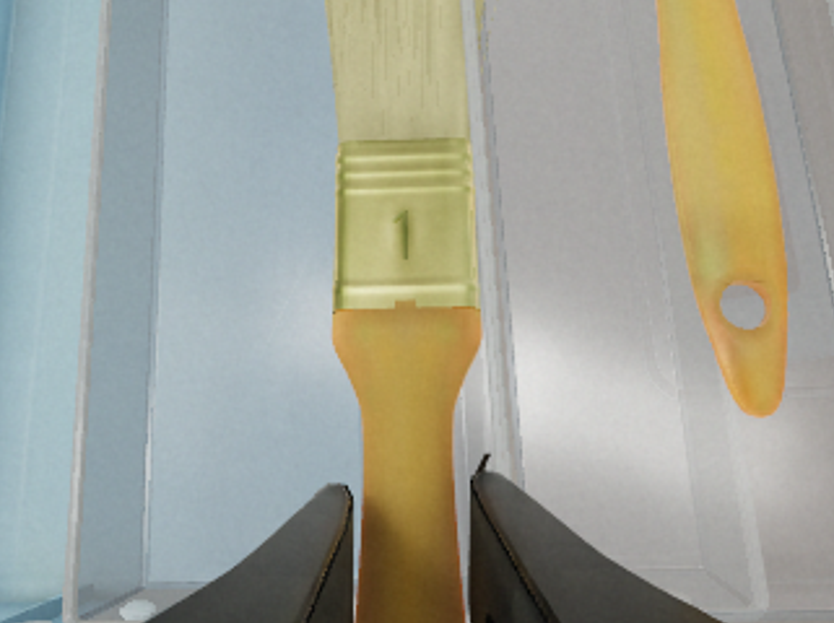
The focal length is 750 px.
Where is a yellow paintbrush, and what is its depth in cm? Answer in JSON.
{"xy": [393, 29], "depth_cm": 12.3}
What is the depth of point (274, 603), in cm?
5.7
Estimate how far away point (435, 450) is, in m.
0.100
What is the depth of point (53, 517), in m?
0.229
